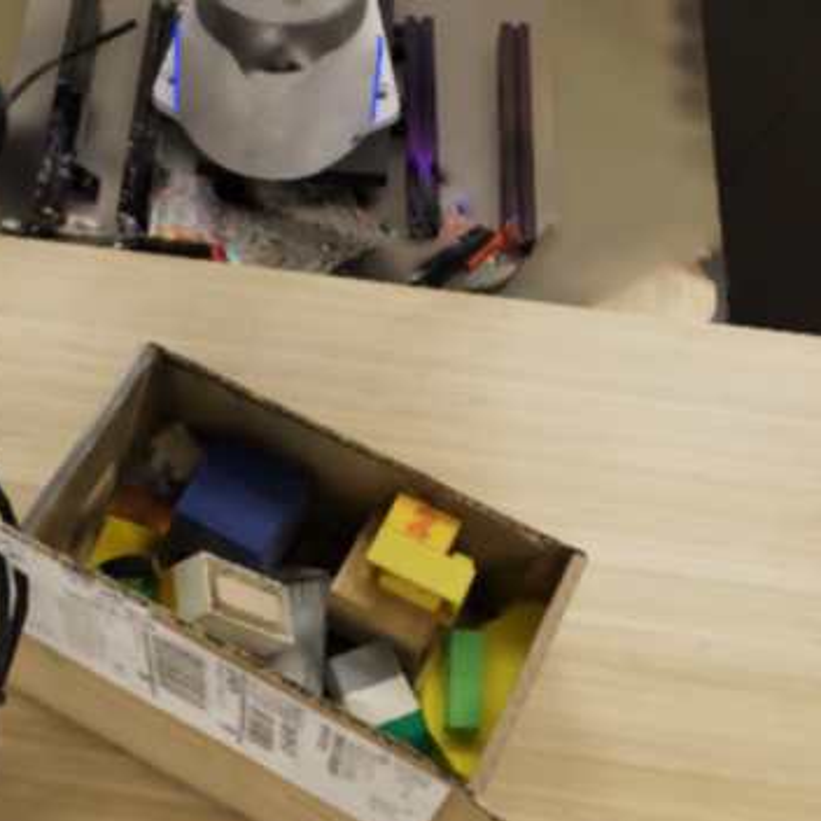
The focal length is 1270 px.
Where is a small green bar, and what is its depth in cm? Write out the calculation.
Location: (462, 700)
Endpoints: (461, 734), (466, 630)
Size in the image = √((466 − 461)² + (734 − 630)²) = 104 px
Actual size ≈ 4.9 cm
Depth = focal length × actual size ÷ size in the image = 1270 × 4.9 ÷ 104 = 59.8 cm
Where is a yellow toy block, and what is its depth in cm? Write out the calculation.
Location: (420, 577)
Endpoints: (378, 533), (471, 580)
Size in the image = √((471 − 378)² + (580 − 533)²) = 104 px
Actual size ≈ 4.8 cm
Depth = focal length × actual size ÷ size in the image = 1270 × 4.8 ÷ 104 = 58.6 cm
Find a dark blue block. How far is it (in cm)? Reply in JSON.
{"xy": [236, 525], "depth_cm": 63.0}
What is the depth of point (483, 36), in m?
1.039
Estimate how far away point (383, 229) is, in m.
0.951
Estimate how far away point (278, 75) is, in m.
0.860
